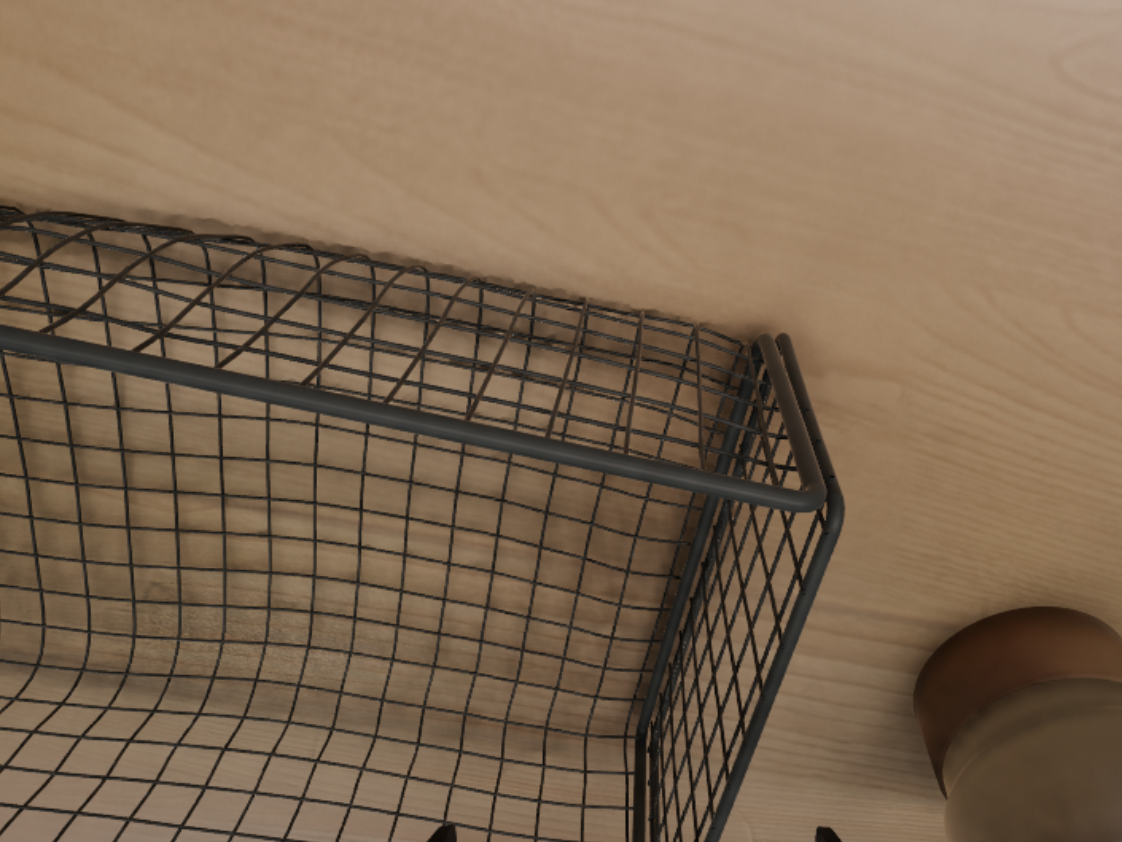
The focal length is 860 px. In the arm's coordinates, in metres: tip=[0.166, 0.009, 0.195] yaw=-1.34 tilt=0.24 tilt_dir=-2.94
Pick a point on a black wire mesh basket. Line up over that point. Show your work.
Black wire mesh basket: pixel (452, 428)
Spot straight below the gripper: (644, 447)
Gap right in the picture ~ -0.028 m
Gap up in the picture ~ 0.052 m
Picture right, in the arm's axes = (cos(yaw), sin(yaw)) = (cos(-1.34), sin(-1.34)) = (0.229, -0.973)
Picture up, in the arm's axes = (-sin(yaw), cos(yaw)) = (0.973, 0.229)
Move = gap right * picture right + gap up * picture up = -0.028 * (0.229, -0.973) + 0.052 * (0.973, 0.229) = (0.044, 0.039) m
Target = tip + move = (0.166, 0.009) + (0.044, 0.039) = (0.210, 0.048) m
Length of the move = sqrt(0.044**2 + 0.039**2) = 0.059 m
Lined up to begin with (within 0.02 m)? 0.059 >= 0.02, so no
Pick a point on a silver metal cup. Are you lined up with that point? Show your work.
Silver metal cup: pixel (1089, 823)
Spot straight below the gripper: (644, 447)
Gap right in the picture ~ 0.102 m
Gap up in the picture ~ -0.056 m
Picture right, in the arm's axes = (cos(yaw), sin(yaw)) = (cos(-1.34), sin(-1.34)) = (0.229, -0.973)
Picture up, in the arm's axes = (-sin(yaw), cos(yaw)) = (0.973, 0.229)
Move = gap right * picture right + gap up * picture up = 0.102 * (0.229, -0.973) + (-0.056) * (0.973, 0.229) = (-0.031, -0.112) m
Target = tip + move = (0.166, 0.009) + (-0.031, -0.112) = (0.135, -0.103) m
Length of the move = sqrt((-0.031)**2 + (-0.112)**2) = 0.116 m
Lined up (within 0.02 m)? 0.116 >= 0.02, so no
